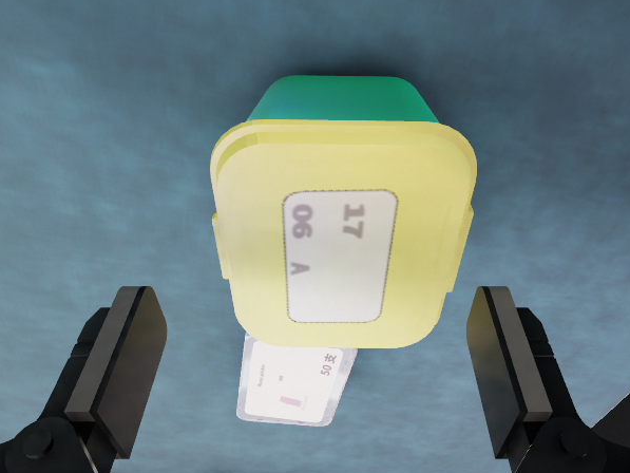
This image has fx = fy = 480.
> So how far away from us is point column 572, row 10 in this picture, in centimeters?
16.3 cm from the camera.
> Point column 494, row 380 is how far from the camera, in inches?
Looks like 4.3 in.
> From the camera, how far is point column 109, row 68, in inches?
The camera is 7.3 in from point column 109, row 68.
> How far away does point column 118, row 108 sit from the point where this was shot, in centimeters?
Roughly 19.4 cm.
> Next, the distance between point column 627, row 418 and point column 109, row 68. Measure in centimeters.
About 55.7 cm, straight-line.
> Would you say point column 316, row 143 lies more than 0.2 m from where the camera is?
No.
